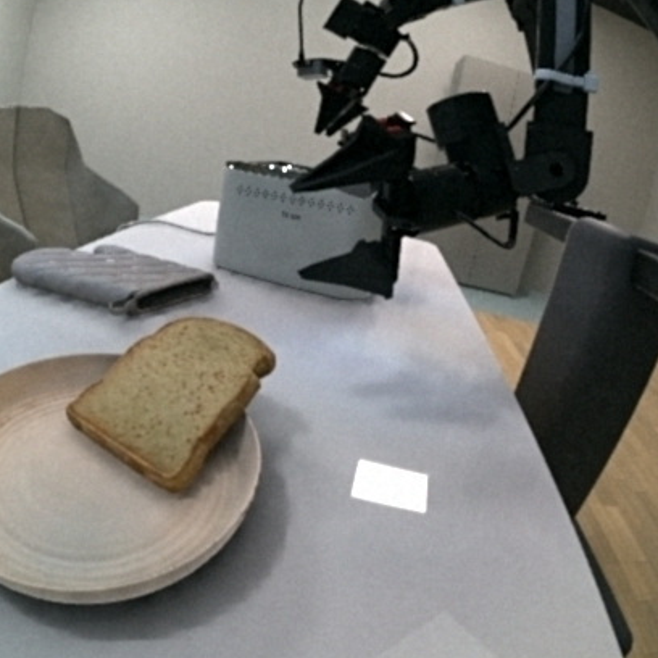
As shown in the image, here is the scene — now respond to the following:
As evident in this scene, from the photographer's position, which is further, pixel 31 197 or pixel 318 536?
pixel 31 197

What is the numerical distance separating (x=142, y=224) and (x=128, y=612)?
0.867 metres

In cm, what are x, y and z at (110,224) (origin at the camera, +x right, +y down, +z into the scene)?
(-55.6, -26.2, 104.5)

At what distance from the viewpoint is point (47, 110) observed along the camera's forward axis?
83.4cm

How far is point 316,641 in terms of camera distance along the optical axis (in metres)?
0.202

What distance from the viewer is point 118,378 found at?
31.7 centimetres

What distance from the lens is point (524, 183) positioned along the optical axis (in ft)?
1.133

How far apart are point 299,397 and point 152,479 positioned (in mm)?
185

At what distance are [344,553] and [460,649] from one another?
95mm

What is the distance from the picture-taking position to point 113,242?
76.9 cm

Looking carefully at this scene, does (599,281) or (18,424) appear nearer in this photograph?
(18,424)

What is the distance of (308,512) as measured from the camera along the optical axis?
11.53 inches

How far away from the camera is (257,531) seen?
10.58 inches

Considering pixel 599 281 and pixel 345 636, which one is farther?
pixel 599 281

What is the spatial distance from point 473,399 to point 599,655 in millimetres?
309

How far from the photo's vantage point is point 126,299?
492mm

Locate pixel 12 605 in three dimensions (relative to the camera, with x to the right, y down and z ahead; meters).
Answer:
(-0.172, 0.148, 0.171)
